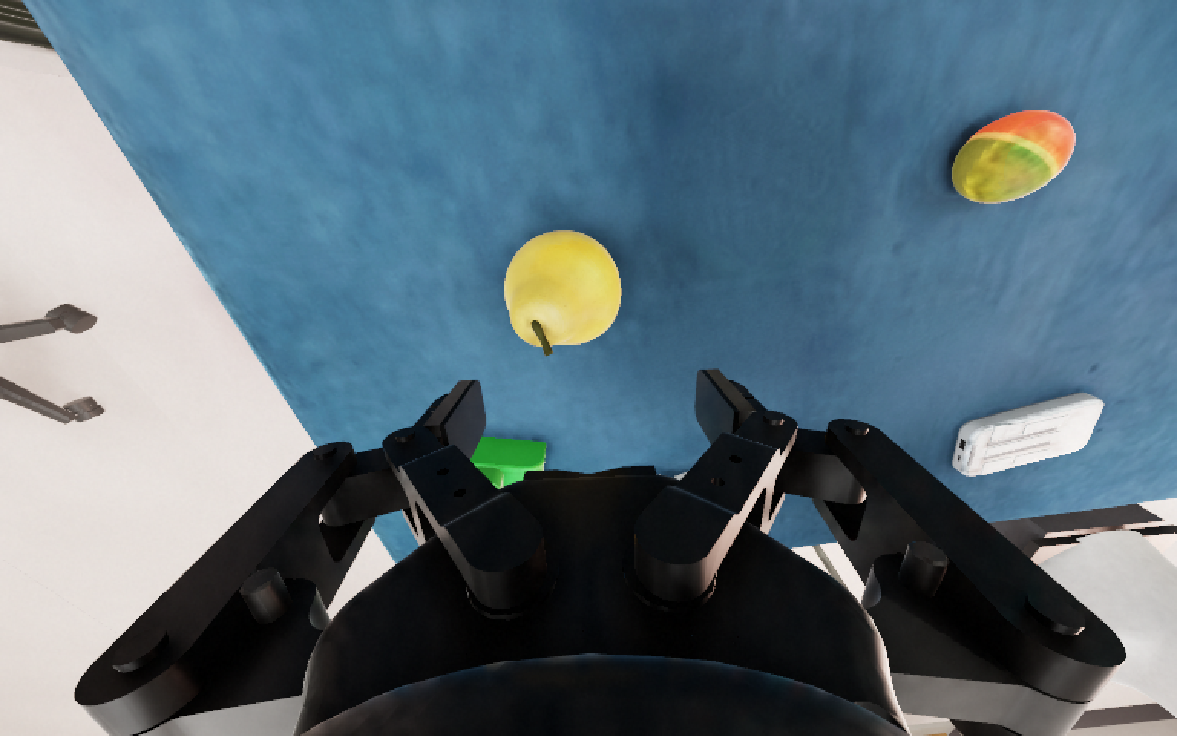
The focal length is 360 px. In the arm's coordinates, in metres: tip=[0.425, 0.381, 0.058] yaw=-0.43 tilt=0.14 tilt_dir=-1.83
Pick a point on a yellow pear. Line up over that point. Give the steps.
Yellow pear: pixel (560, 310)
Going straight down, the gripper lands at: (584, 326)
Error right in the image: about -0.012 m
Error up in the image: about 0.015 m
Image right, in the arm's axes = (cos(yaw), sin(yaw)) = (cos(-0.43), sin(-0.43)) = (0.909, -0.417)
Image up, in the arm's axes = (-sin(yaw), cos(yaw)) = (0.417, 0.909)
Move = error right * image right + error up * image up = -0.012 * (0.909, -0.417) + 0.015 * (0.417, 0.909) = (-0.005, 0.019) m
Target = tip + move = (0.425, 0.381) + (-0.005, 0.019) = (0.420, 0.400) m
Length of the move = sqrt((-0.005)^2 + 0.019^2) = 0.01965 m
Already lined up (within 0.02 m)? 0.01965 < 0.02, so yes
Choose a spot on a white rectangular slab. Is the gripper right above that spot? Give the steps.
White rectangular slab: pixel (995, 439)
Going straight down, the gripper lands at: (584, 326)
Error right in the image: about 0.375 m
Error up in the image: about -0.158 m
Image right, in the arm's axes = (cos(yaw), sin(yaw)) = (cos(-0.43), sin(-0.43)) = (0.909, -0.417)
Image up, in the arm's axes = (-sin(yaw), cos(yaw)) = (0.417, 0.909)
Move = error right * image right + error up * image up = 0.375 * (0.909, -0.417) + (-0.158) * (0.417, 0.909) = (0.275, -0.300) m
Target = tip + move = (0.425, 0.381) + (0.275, -0.300) = (0.700, 0.081) m
Length of the move = sqrt(0.275^2 + (-0.300)^2) = 0.407 m
Lined up (within 0.02 m)? 0.407 >= 0.02, so no
